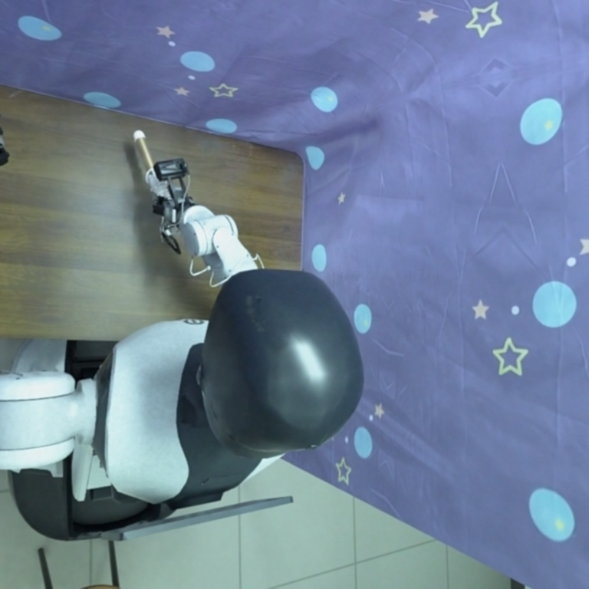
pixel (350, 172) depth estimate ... 127.0 cm
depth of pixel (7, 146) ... 116.6 cm
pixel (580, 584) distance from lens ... 70.9 cm
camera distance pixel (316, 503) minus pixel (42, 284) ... 114.1 cm
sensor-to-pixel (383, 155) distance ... 114.3 cm
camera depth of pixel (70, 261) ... 121.5 cm
